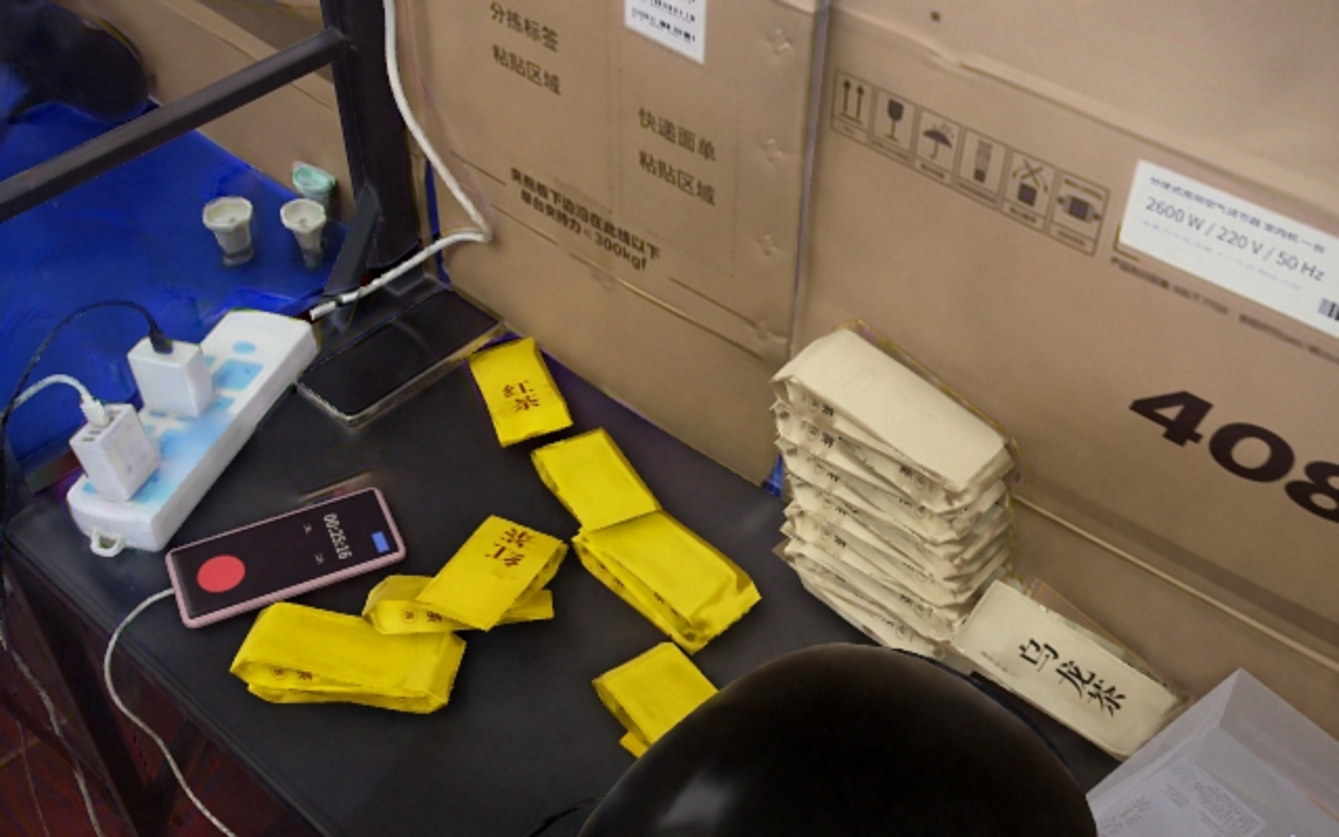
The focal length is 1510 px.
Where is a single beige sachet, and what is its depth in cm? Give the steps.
Location: (1078, 664)
Edges: (1046, 713), (1095, 634)
Size in pixels = √((1095 - 1046)² + (713 - 634)²) = 93 px
Actual size ≈ 5.9 cm
Distance from the camera = focal length × actual size / size in pixels = 1510 × 5.9 / 93 = 95.8 cm
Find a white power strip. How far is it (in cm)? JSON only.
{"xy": [183, 471], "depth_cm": 109.0}
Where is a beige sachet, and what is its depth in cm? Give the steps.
Location: (896, 635)
Edges: (772, 548), (945, 656)
Size in pixels = √((945 - 772)² + (656 - 548)²) = 204 px
Actual size ≈ 14.0 cm
Distance from the camera = focal length × actual size / size in pixels = 1510 × 14.0 / 204 = 103.6 cm
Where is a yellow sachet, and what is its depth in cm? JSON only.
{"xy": [471, 576], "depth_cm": 101.7}
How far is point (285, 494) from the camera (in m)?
1.12
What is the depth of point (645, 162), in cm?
101.9
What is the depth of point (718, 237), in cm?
101.1
